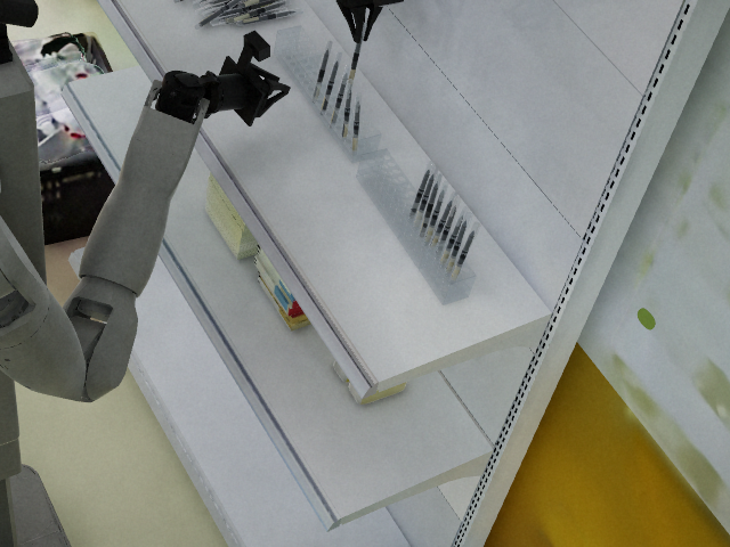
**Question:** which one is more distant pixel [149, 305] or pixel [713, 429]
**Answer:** pixel [149, 305]

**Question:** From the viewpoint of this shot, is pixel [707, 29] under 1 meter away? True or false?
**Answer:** false

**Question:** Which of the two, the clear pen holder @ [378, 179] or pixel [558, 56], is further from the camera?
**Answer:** the clear pen holder @ [378, 179]

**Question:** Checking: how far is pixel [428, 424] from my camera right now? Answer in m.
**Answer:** 2.46 meters

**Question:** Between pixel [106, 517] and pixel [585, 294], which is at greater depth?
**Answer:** pixel [106, 517]

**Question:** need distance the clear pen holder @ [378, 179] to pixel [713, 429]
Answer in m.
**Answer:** 0.67 meters

